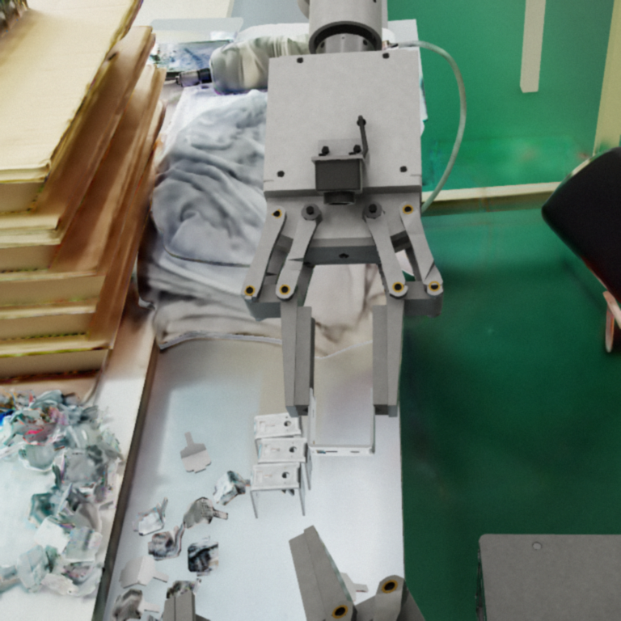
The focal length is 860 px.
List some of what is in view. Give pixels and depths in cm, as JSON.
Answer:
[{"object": "small silver insert", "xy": [149, 525], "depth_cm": 58.8}]

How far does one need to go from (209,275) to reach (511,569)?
456 mm

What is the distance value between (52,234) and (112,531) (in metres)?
0.200

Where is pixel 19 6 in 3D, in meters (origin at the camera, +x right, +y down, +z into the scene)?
(-0.248, -0.259, 0.728)

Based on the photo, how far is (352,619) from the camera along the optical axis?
0.291 meters

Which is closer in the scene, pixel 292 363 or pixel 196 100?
pixel 292 363

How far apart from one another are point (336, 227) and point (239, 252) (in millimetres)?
262

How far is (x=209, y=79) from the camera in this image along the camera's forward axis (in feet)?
3.022

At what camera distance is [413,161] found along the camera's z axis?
48.1cm

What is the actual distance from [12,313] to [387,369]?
309 millimetres

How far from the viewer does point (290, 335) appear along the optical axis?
45.9 cm

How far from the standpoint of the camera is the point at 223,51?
0.909 metres

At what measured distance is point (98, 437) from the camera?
0.620 m

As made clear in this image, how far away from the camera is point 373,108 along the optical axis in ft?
1.631

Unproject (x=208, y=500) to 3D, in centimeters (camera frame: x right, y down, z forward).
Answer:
(-7.0, 13.0, 58.9)

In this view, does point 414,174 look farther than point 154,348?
No

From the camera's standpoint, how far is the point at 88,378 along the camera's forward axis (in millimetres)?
670

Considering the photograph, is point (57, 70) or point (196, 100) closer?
point (57, 70)
